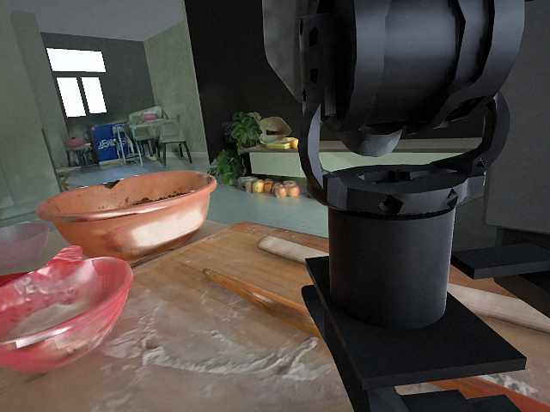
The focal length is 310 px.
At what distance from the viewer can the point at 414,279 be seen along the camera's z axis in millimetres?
136

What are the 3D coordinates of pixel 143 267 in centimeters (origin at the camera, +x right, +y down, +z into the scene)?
(-22.0, 10.2, 49.4)

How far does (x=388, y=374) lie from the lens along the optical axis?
0.396ft

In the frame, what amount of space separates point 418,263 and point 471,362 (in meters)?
0.041

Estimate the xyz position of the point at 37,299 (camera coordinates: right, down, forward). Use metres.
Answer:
(-0.304, 0.120, 0.369)

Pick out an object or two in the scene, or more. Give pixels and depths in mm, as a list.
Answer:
- red handled bowl (35, 310): 364 mm
- wooden rolling pin (282, 312): 325 mm

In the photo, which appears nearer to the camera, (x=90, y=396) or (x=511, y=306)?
(x=90, y=396)

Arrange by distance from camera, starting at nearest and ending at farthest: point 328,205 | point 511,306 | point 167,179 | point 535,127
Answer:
point 328,205 → point 511,306 → point 535,127 → point 167,179

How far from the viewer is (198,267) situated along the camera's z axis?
478 mm

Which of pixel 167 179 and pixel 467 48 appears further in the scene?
pixel 167 179

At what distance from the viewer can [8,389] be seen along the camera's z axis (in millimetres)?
271

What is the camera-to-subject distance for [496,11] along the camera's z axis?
0.342 feet

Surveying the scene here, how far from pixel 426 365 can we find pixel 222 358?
218mm

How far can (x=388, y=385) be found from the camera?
0.400ft

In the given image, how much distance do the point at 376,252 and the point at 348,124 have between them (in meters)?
0.056

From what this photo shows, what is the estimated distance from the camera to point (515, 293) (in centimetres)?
18.9

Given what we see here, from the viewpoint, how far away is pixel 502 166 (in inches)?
20.29

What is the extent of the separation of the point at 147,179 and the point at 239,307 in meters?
0.541
